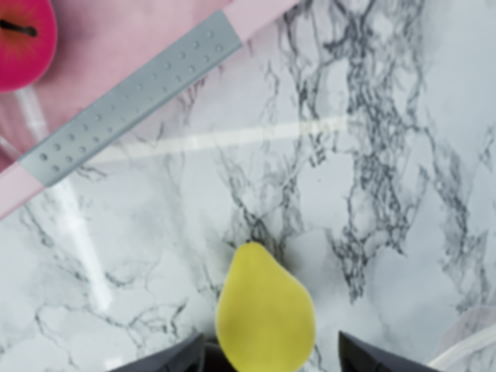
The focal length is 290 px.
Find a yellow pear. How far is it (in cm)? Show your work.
Pixel: (264, 316)
Edge pixels: (224, 283), (305, 362)
Apparent span = sqrt((305 - 224)^2 + (362 - 283)^2) = 113 px
Physical span: about 6.7 cm
Depth = focal length * physical span / apparent span = 290 * 6.7 / 113 = 17.2 cm
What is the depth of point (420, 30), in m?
0.18
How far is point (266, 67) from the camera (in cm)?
17.3
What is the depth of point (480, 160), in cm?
21.3
